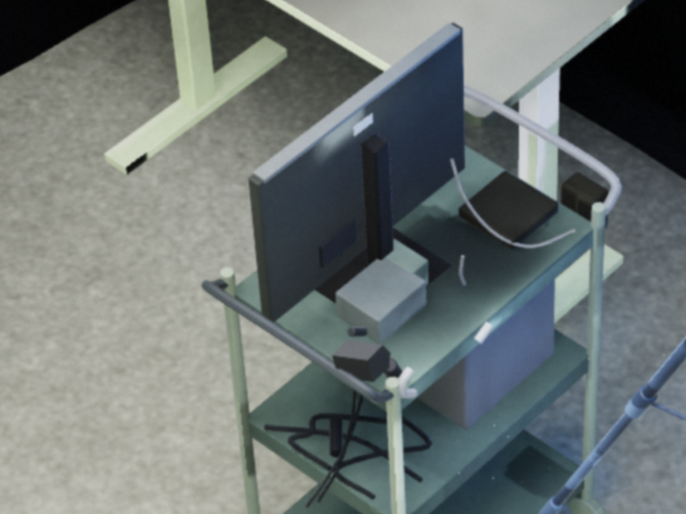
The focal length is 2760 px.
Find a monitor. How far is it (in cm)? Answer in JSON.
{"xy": [338, 218], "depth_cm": 460.4}
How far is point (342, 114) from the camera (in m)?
4.461
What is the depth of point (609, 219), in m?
6.061
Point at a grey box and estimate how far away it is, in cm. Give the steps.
Position in the image: (401, 304)
Edge pixels: (359, 272), (403, 325)
Size in pixels = sqrt((403 - 359)^2 + (325 - 272)^2) = 69 px
True size ≈ 11.6 cm
Depth = focal length * true size / size in pixels = 2760 * 11.6 / 69 = 464.0 cm
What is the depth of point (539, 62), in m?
5.137
